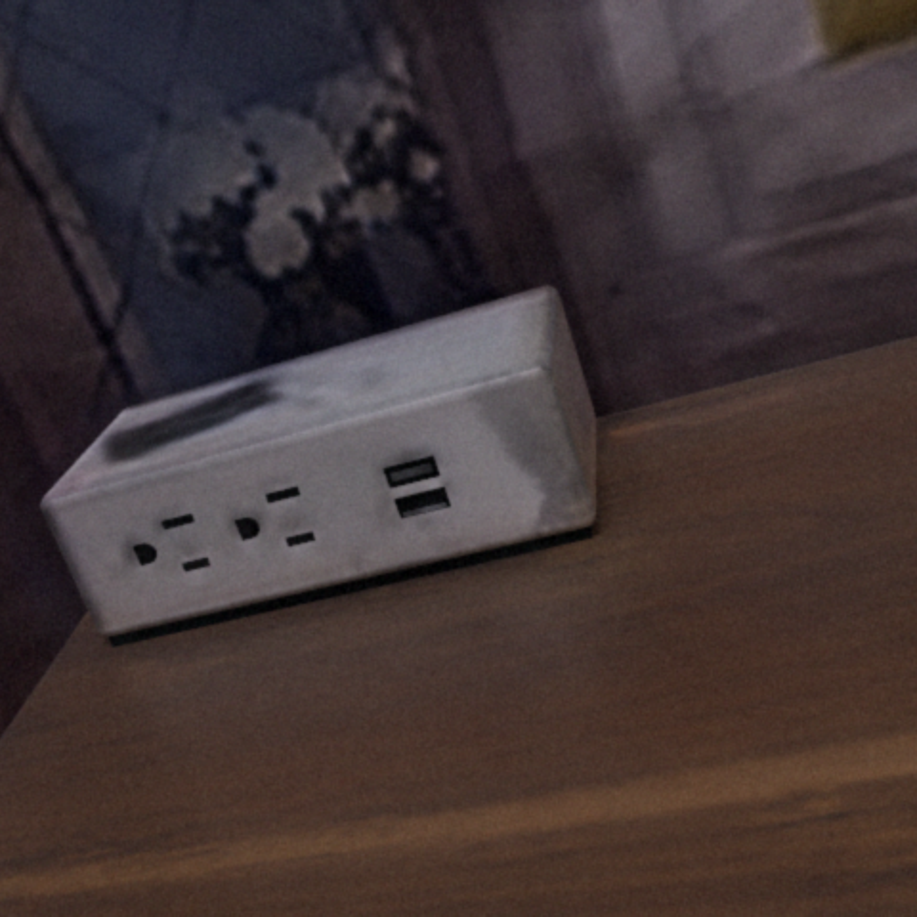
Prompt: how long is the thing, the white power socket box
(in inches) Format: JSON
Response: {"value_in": 5.7}

